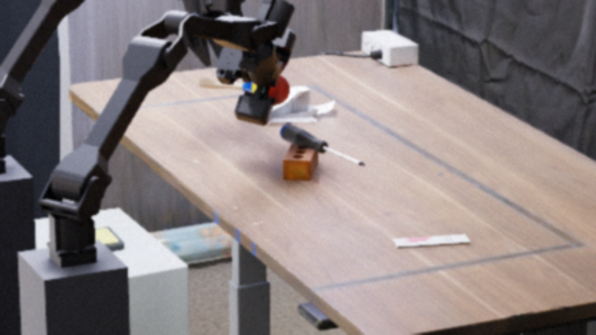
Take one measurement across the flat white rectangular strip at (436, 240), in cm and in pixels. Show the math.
Physical size ≈ 12.6 cm
Endpoints: (393, 243), (468, 239)
Size in pixels = √((468 − 393)² + (243 − 239)²) = 75 px
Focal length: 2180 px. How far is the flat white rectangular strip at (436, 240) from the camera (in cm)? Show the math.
Distance from the camera = focal length × physical size / size in pixels = 2180 × 12.6 / 75 = 366.2 cm
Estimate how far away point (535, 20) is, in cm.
439.3
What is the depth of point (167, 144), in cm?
410.7
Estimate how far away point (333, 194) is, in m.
3.828
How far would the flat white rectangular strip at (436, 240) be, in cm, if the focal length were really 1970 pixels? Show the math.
Distance from the camera = focal length × physical size / size in pixels = 1970 × 12.6 / 75 = 331.0 cm
